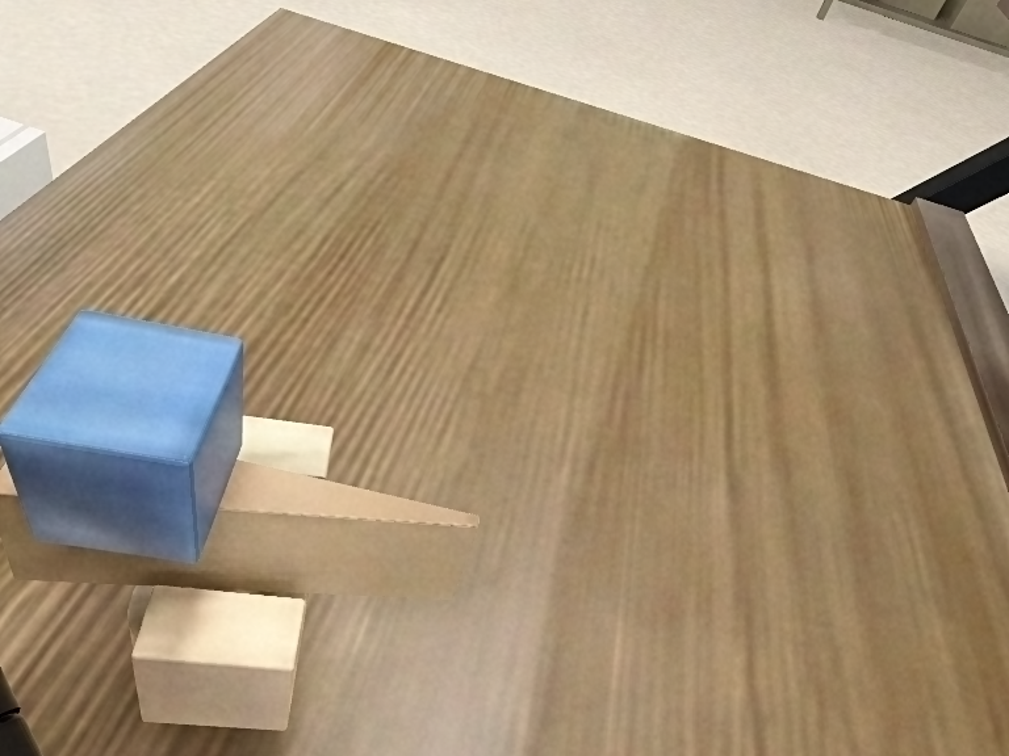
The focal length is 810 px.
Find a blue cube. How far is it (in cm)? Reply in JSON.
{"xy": [133, 469], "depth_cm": 12.3}
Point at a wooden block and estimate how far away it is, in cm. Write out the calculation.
Pixel: (176, 667)
Edge pixels: (132, 651), (298, 662)
Size in the image = sqrt((298 - 132)^2 + (662 - 651)^2) = 166 px
Physical size: about 2.9 cm
Depth = focal length * physical size / size in the image = 810 * 2.9 / 166 = 14.2 cm
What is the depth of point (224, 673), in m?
0.151
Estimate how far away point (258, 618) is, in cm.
15.6
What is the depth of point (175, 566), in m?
0.164
